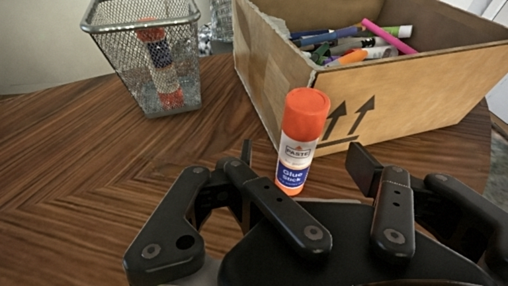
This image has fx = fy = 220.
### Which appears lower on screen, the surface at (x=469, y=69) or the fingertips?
The fingertips.

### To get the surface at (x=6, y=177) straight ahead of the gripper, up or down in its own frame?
Down.

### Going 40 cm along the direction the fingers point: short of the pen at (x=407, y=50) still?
No.

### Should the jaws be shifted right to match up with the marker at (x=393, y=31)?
Yes.

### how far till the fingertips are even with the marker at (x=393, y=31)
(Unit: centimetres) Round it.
Roughly 19 cm.

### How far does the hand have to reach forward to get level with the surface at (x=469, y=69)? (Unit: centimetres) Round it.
Roughly 5 cm.

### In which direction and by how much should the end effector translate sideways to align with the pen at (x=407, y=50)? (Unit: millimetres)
Right by 163 mm.

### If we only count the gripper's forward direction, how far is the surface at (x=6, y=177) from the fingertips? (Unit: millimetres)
Roughly 21 mm.

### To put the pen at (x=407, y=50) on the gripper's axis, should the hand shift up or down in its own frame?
Up.

